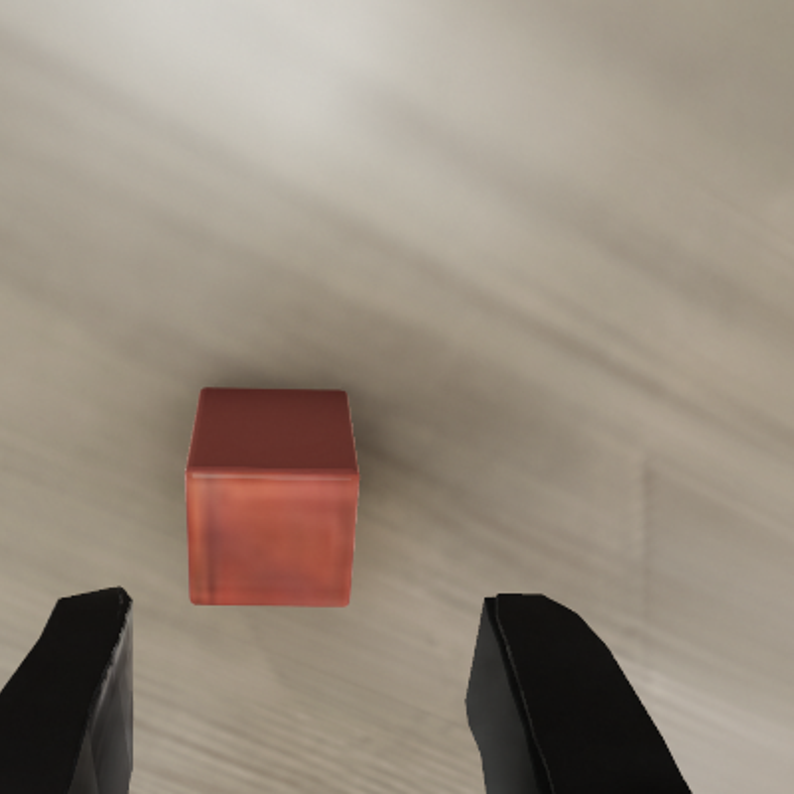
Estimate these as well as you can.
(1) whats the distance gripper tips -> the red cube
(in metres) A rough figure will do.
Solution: About 0.03 metres.
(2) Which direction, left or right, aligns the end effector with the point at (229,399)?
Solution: Hmm, left.
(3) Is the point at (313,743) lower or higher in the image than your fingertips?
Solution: The point at (313,743) is lower in the image.
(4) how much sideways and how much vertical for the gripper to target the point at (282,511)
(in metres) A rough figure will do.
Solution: Roughly 0.00 metres left and 0.01 metres up.
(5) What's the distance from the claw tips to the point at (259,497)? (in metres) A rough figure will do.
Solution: 0.03 metres from the fingertips.
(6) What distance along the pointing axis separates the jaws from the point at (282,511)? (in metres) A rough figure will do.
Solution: 0.02 metres.
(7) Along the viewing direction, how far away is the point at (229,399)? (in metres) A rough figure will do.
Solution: That's 0.16 metres.
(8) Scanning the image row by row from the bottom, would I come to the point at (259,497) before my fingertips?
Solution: No.
